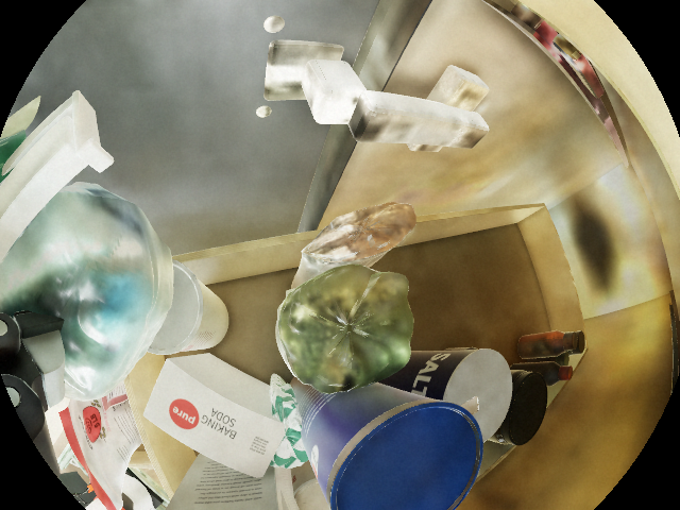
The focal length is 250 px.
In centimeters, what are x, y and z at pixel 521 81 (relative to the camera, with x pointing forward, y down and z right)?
(9.6, -10.7, 11.1)

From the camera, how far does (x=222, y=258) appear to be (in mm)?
194

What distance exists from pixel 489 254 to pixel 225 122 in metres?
0.434

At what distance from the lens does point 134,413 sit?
11.9cm

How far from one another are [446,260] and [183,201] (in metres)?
0.343

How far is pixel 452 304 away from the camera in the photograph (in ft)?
1.079

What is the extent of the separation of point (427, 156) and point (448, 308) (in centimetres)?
23.5

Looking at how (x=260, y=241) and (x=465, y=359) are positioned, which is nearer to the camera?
(x=465, y=359)

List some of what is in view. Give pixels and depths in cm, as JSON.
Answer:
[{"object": "small reddish bottle", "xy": [559, 344], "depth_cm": 26.1}]

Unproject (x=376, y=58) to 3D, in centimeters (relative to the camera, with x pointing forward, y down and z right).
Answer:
(9.5, -9.7, 1.8)

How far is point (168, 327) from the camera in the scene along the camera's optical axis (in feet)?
0.434

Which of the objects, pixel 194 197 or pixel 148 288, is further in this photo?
pixel 194 197

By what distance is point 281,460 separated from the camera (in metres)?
0.121

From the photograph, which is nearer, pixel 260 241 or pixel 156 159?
pixel 156 159

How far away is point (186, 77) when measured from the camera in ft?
0.225

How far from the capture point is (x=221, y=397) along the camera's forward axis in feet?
0.412

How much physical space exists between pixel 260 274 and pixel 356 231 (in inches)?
6.38

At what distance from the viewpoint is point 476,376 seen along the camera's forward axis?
154 millimetres
